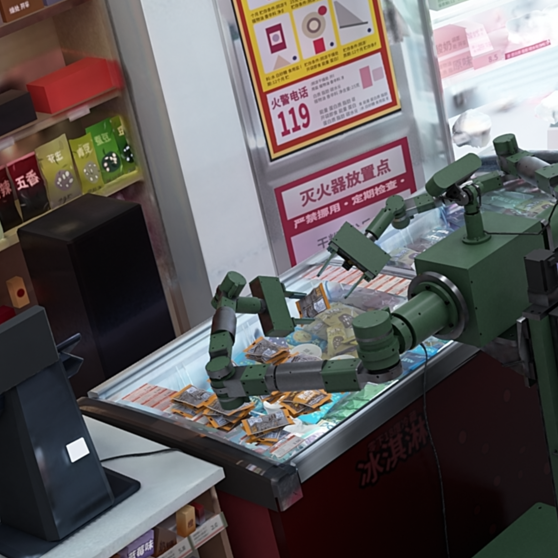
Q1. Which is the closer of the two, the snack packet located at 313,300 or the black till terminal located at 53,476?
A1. the black till terminal

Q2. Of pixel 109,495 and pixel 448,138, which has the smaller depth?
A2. pixel 109,495

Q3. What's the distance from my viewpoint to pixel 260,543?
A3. 12.2 feet

